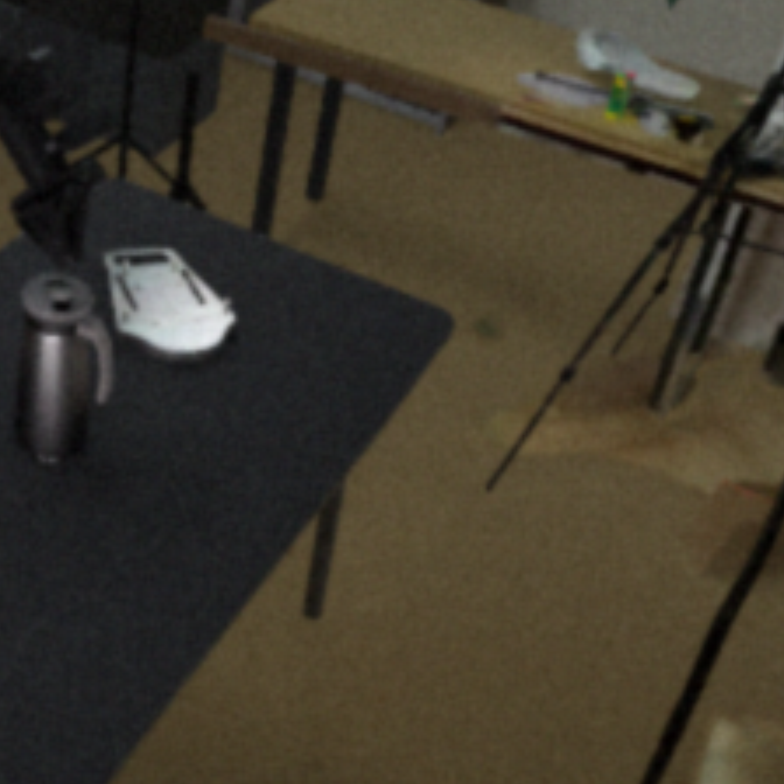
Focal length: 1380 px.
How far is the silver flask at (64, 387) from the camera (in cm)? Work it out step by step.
Physical span ≈ 11.8 cm
Opposite edges: (17, 382), (108, 392)
Apparent span = √((108 − 17)² + (392 − 382)²) = 92 px
Distance from the camera = focal length × physical span ÷ apparent span = 1380 × 11.8 ÷ 92 = 177.0 cm
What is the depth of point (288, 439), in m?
1.981
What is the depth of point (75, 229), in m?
1.721
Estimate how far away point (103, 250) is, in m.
2.255
